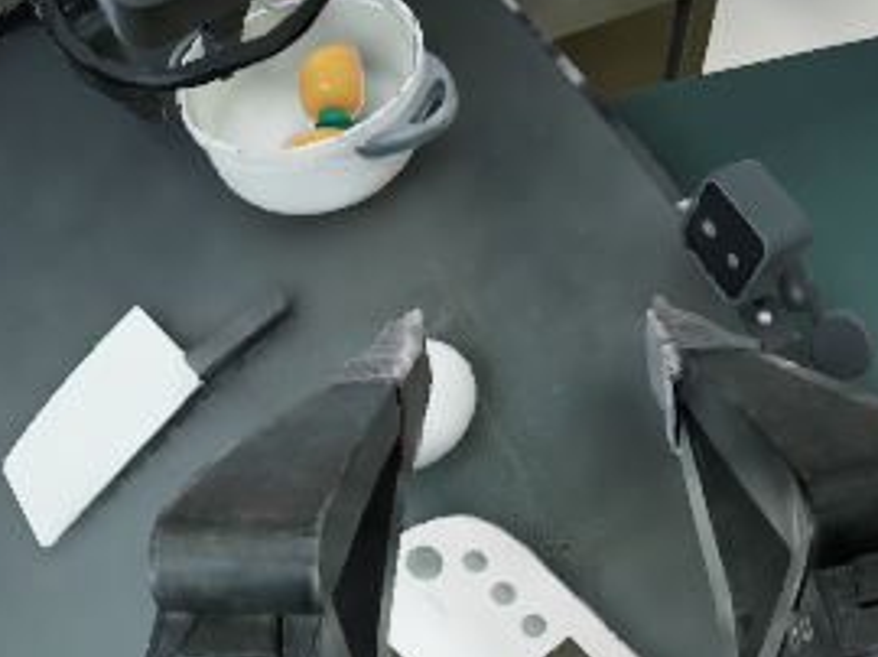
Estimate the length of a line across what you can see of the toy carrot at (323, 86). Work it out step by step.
Real size: about 3.3 cm
Edges: (296, 86), (363, 86)
Size in the image = 363 - 296 = 67 px
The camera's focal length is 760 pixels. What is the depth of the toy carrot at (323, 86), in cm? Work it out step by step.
Depth = focal length * real size / size in the image = 760 * 3.3 / 67 = 37.4 cm
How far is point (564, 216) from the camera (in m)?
0.346
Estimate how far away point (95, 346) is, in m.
0.312
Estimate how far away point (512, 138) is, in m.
0.374
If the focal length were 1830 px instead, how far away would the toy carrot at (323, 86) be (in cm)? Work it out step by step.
Depth = focal length * real size / size in the image = 1830 * 3.3 / 67 = 90.1 cm
